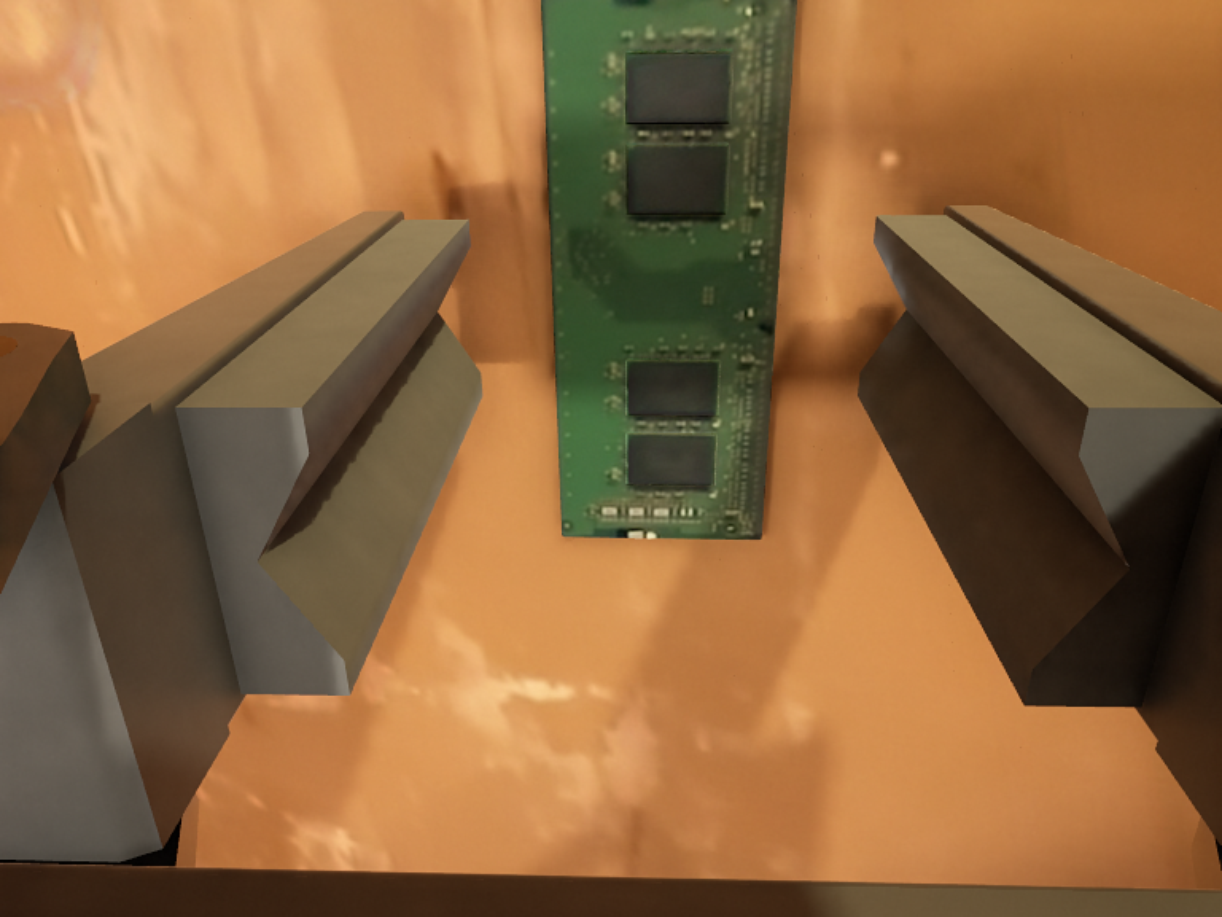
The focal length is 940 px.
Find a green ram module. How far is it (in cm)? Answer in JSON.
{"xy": [697, 199], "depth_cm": 11.3}
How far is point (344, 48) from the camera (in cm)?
11.0
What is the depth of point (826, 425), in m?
0.128
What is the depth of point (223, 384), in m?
0.058
